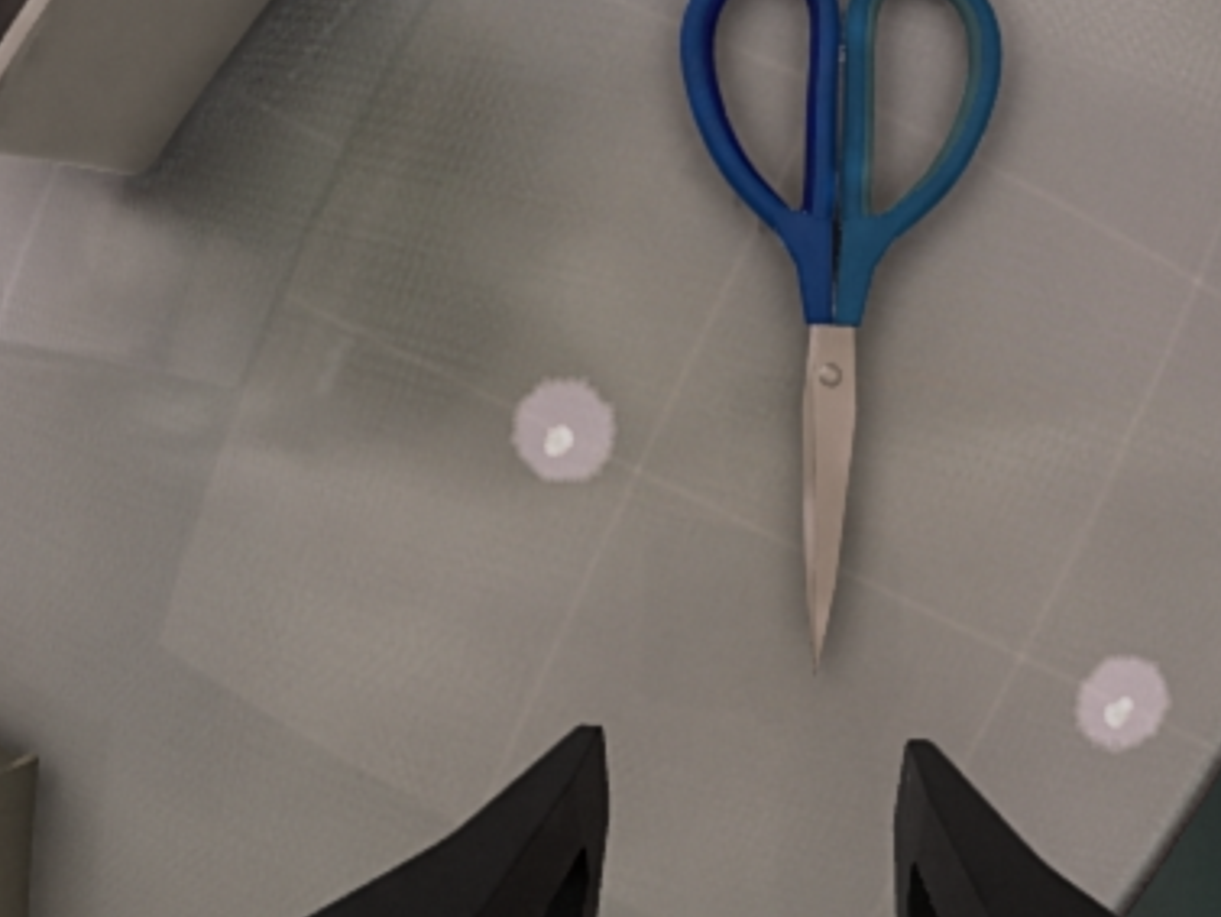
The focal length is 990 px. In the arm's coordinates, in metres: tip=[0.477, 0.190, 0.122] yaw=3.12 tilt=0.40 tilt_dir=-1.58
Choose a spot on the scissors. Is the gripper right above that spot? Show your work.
Scissors: at (753, 189)
Going straight down, the gripper lands at: (766, 623)
Gap right in the picture ≈ -0.005 m
Gap up in the picture ≈ 0.090 m
Picture right, in the arm's axes = (cos(yaw), sin(yaw)) = (cos(3.12), sin(3.12)) = (-1.000, 0.022)
Picture up, in the arm's axes = (-sin(yaw), cos(yaw)) = (-0.022, -1.000)
Move = gap right * picture right + gap up * picture up = -0.005 * (-1.000, 0.022) + 0.090 * (-0.022, -1.000) = (0.003, -0.090) m
Target = tip + move = (0.477, 0.190) + (0.003, -0.090) = (0.480, 0.100) m
Length of the move = sqrt(0.003^2 + (-0.090)^2) = 0.090 m
Lined up (within 0.02 m)? 0.090 >= 0.02, so no
